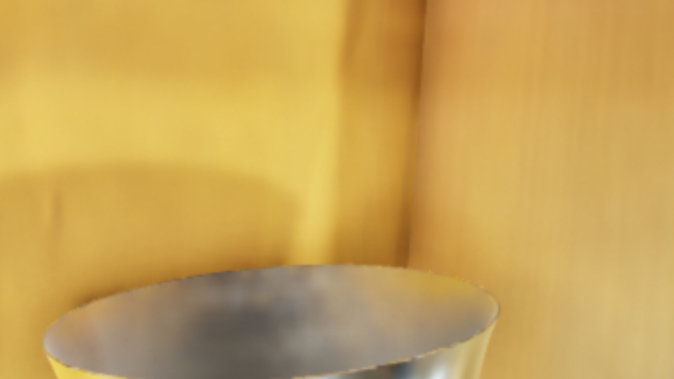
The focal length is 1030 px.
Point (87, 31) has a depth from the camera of 19 cm.
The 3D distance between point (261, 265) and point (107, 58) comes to 5 cm.
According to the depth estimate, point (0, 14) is 19 cm from the camera.
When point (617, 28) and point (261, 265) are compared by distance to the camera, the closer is point (617, 28).
